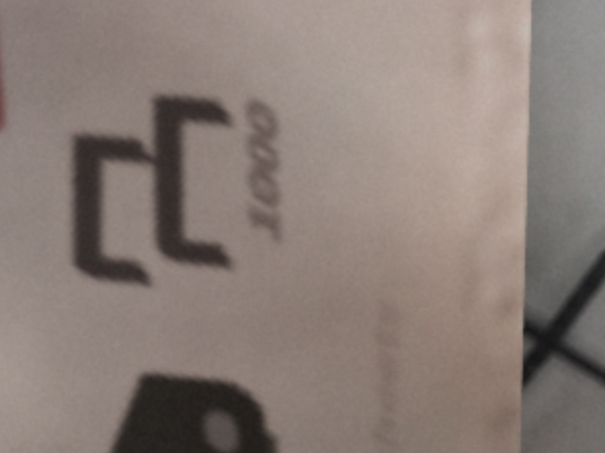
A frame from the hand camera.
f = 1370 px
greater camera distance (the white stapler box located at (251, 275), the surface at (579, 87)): the surface at (579, 87)
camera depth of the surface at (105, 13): 0.12 metres
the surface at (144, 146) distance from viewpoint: 0.12 metres
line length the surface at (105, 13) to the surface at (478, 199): 0.04 metres
